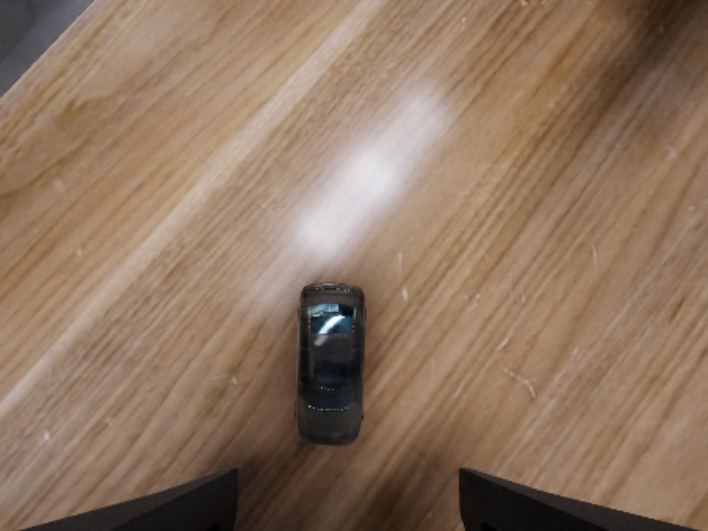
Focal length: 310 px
- Now determine: point <657, 500> or the dark grey toy car located at <331, 425>, which is farther from the camera?
- point <657, 500>
- How far is point <575, 445> from where the picture was taken (centimetres)?
- roughly 15.7 cm
- depth of point <262, 224>
[centimetres]
- roughly 15.5 cm
- Can you estimate how far point <592, 82> is from the dark grey toy car located at <331, 425> (centimetres)?
- roughly 21.5 cm
- Can you estimate how far point <657, 500> is from point <450, 503> (centimetres)?
- roughly 9.8 cm
